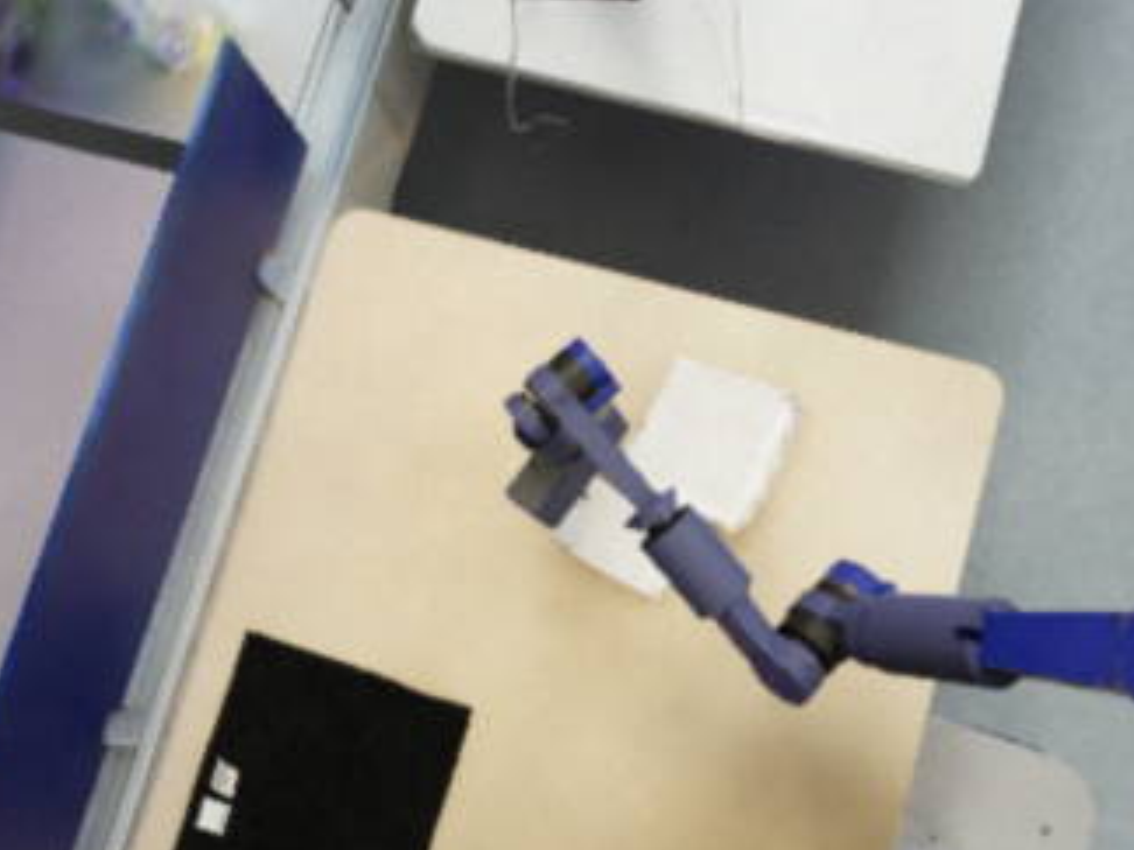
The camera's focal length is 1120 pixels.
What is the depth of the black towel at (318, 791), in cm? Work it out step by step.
Physical span: about 31.0 cm
Edges: (203, 752), (433, 831)
Apparent span = sqrt((433 - 203)^2 + (831 - 752)^2) = 243 px
Distance = focal length * physical span / apparent span = 1120 * 31.0 / 243 = 142.9 cm
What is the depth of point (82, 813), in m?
1.326
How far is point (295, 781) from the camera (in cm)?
139.9
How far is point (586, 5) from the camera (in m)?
1.490
